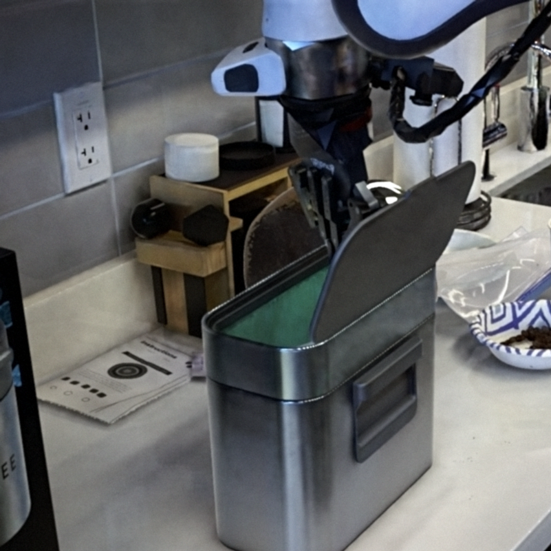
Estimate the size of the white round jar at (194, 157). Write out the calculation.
Real span ≈ 6.3 cm
Edge pixels: (165, 157), (218, 157)
Span in pixels = 218 − 165 = 53 px
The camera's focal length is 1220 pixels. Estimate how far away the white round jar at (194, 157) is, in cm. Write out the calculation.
Distance from the camera = focal length × real span ÷ span in pixels = 1220 × 6.3 ÷ 53 = 145.0 cm
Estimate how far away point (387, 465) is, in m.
1.115
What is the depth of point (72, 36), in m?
1.337
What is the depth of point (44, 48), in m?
1.307
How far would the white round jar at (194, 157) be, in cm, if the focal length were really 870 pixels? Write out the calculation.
Distance from the camera = focal length × real span ÷ span in pixels = 870 × 6.3 ÷ 53 = 103.4 cm
